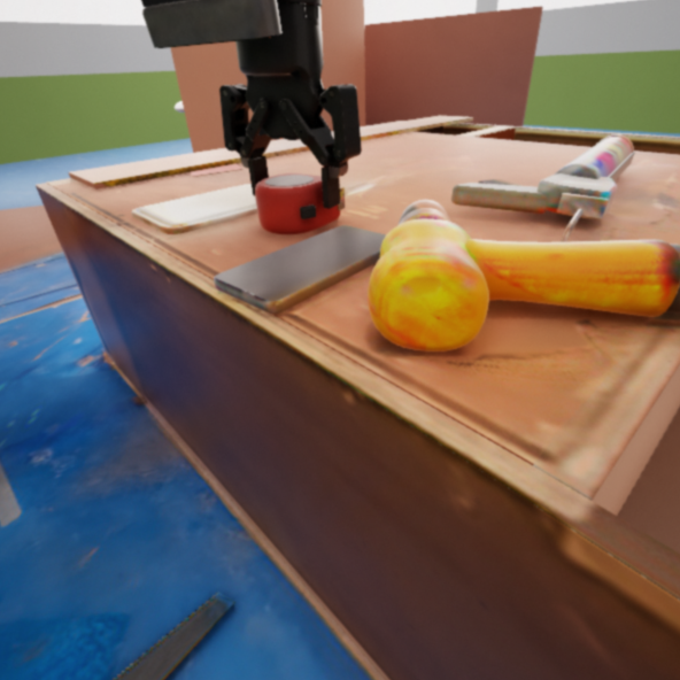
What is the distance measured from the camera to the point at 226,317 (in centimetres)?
32.1

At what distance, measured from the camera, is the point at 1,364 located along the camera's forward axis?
86.6 centimetres

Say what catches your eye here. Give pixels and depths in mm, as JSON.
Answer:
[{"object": "dark grey phone", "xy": [301, 275], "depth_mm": 325}, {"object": "red tape measure", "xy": [296, 195], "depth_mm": 410}, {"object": "grey caulk gun", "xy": [580, 193], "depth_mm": 399}, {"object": "yellow cordless drill", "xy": [412, 283], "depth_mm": 222}]

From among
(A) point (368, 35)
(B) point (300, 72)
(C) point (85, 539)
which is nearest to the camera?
(B) point (300, 72)

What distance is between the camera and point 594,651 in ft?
0.564

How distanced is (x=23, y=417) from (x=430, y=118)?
3.926ft

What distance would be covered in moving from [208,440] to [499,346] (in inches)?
15.55

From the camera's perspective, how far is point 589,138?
1001mm

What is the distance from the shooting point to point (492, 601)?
212mm

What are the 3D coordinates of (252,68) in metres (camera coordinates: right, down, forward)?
(-0.073, -0.228, 0.356)

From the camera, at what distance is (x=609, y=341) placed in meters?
0.249

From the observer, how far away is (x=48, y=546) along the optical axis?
1.725ft

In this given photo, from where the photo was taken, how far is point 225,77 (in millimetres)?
1577

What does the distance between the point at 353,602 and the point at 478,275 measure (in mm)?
308

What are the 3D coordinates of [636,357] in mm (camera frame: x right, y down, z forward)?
(168, 10, 235)

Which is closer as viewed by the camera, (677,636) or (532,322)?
(677,636)

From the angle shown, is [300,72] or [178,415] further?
[178,415]

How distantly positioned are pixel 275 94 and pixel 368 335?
10.32 inches
